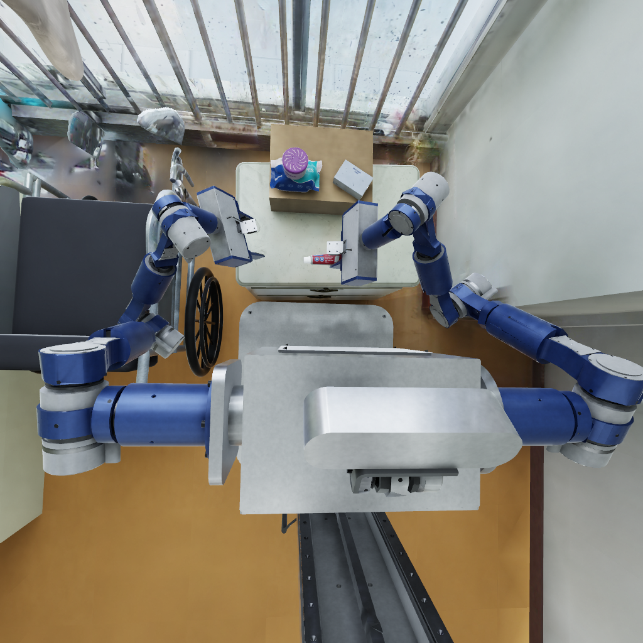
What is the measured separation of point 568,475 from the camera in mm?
1389

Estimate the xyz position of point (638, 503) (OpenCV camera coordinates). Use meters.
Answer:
(0.997, 0.574, 1.111)

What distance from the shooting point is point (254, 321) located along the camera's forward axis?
3.811 ft

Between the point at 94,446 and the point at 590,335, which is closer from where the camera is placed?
the point at 94,446

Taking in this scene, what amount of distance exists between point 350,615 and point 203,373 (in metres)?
0.978

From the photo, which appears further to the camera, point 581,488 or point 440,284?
point 581,488

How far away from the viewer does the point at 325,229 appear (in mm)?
1046

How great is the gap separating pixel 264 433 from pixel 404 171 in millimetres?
946

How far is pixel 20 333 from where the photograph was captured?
989 mm

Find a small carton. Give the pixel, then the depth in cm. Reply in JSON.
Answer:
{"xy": [351, 184], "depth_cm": 91.4}

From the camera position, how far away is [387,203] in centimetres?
106.5

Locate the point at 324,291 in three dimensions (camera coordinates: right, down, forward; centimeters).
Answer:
(1.1, -9.6, 111.1)

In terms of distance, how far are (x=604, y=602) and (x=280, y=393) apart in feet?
5.184

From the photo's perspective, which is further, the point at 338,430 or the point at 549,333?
the point at 549,333

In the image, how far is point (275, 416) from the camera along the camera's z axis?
1.314 ft

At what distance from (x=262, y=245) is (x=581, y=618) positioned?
1.764 metres

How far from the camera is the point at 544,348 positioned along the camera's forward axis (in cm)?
57.0

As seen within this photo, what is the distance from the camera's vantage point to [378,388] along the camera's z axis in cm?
26.4
